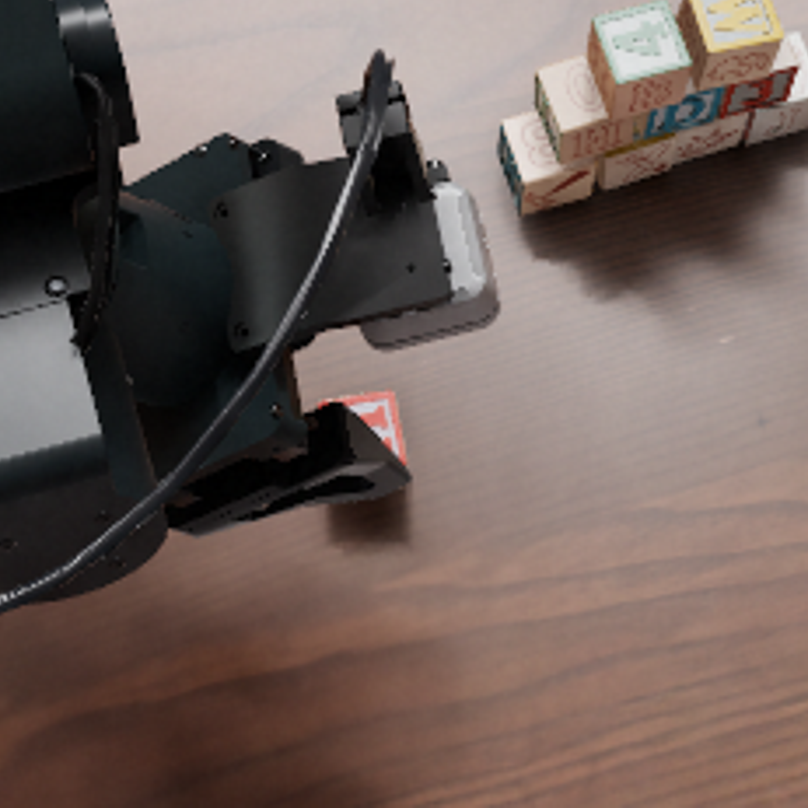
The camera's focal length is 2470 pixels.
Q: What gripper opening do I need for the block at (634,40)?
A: 3.6 cm
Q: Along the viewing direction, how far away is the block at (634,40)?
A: 90.3 cm
